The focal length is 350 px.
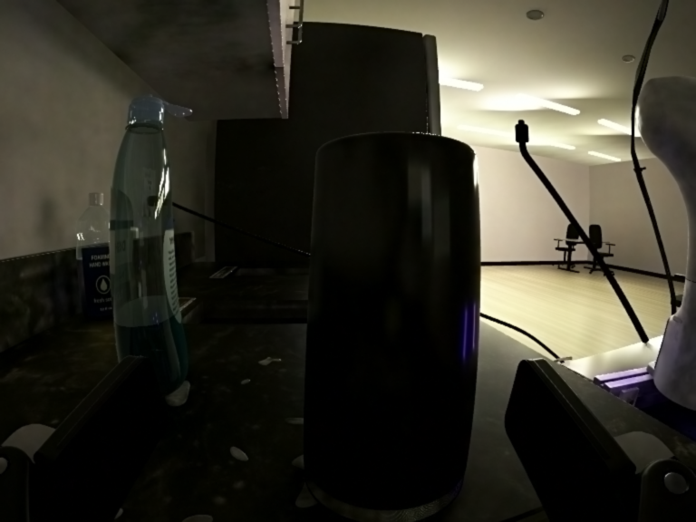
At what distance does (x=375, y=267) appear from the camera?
0.377 feet

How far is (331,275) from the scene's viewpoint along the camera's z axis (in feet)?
0.409

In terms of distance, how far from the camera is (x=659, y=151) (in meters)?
0.268

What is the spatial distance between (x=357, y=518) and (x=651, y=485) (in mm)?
133

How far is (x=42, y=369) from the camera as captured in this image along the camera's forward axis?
0.749 ft

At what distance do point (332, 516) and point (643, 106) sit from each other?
0.472m

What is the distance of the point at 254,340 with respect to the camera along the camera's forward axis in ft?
1.218

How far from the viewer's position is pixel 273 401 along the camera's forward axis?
24.0 cm

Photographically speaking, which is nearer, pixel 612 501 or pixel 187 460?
pixel 612 501

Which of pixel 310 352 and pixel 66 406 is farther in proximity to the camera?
pixel 66 406

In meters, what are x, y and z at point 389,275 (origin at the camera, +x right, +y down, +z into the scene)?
(0.014, 0.005, 0.114)

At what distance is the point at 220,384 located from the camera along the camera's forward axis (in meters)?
0.260

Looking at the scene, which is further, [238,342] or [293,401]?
[238,342]

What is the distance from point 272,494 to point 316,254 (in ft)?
0.402

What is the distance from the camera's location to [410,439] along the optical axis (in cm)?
11.7

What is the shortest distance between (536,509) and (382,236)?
151 mm

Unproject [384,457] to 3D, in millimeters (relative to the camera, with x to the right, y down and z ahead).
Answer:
(14, 76, 118)
